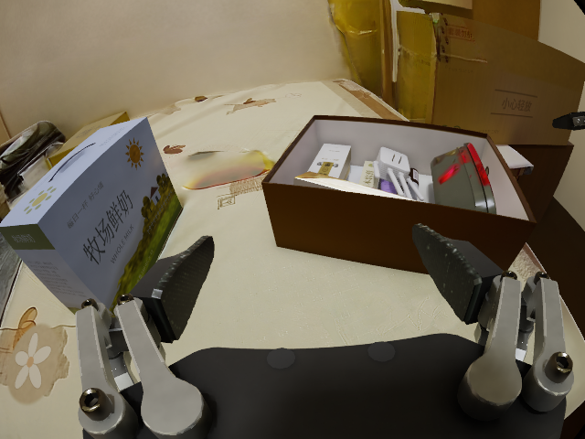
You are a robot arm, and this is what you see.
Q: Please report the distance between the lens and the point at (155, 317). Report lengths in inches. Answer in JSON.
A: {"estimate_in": 2.9}
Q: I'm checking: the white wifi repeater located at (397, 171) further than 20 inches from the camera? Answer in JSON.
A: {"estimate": false}
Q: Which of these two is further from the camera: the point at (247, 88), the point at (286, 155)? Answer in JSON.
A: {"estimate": "point at (247, 88)"}
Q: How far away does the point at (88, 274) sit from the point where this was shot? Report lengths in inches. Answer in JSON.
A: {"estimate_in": 9.7}
